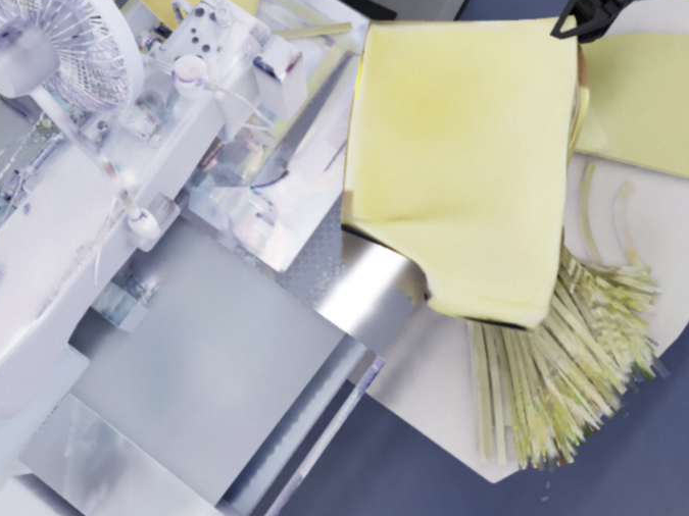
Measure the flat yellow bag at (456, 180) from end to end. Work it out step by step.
Actual size ≈ 44.6 cm
Endpoints: (434, 310), (484, 21)
Size in pixels = sqrt((484 - 434)^2 + (310 - 21)^2) = 293 px
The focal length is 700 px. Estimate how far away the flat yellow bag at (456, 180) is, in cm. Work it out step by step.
Distance from the camera = focal length * actual size / size in pixels = 700 * 44.6 / 293 = 106.6 cm
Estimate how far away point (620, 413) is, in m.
1.296
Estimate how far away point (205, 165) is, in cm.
113.7
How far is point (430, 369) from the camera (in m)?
1.385
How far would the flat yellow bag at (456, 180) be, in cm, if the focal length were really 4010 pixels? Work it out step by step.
Distance from the camera = focal length * actual size / size in pixels = 4010 * 44.6 / 293 = 610.4 cm
